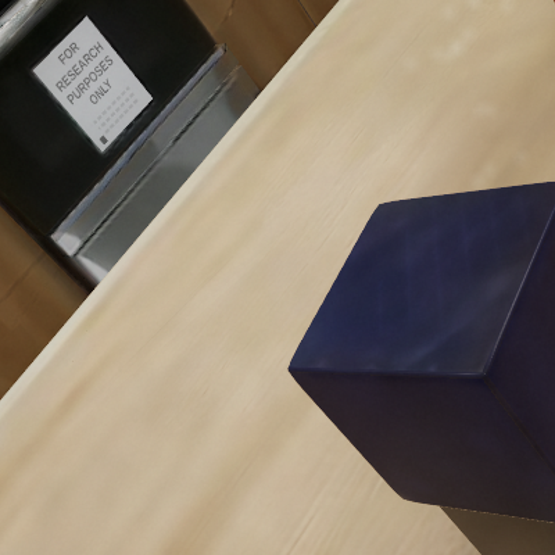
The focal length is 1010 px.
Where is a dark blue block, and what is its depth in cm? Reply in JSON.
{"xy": [529, 408], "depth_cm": 18.4}
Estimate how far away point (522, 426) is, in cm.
18.3
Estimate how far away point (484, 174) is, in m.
0.432
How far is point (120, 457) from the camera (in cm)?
44.1
